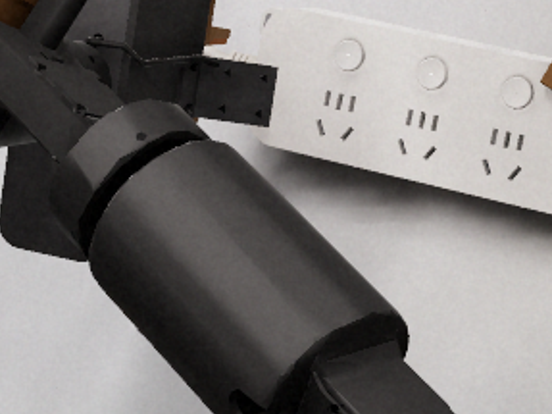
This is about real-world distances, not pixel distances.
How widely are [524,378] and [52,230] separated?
0.718 feet

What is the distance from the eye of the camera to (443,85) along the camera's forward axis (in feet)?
3.240

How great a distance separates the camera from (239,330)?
0.624 meters

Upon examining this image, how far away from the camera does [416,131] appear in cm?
99.3

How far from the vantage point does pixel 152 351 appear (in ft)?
3.209

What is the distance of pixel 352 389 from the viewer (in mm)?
617

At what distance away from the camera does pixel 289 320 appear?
62.0cm

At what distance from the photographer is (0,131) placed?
2.553 feet

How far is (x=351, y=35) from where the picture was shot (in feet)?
3.293

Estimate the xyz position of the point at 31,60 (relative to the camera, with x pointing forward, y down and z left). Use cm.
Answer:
(70.0, -4.8, 8.0)

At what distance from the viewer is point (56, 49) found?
722 millimetres

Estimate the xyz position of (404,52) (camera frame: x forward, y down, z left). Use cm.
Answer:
(99.4, -7.2, -6.0)

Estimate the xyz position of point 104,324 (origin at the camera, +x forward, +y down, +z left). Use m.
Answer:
(0.993, 0.054, 0.079)
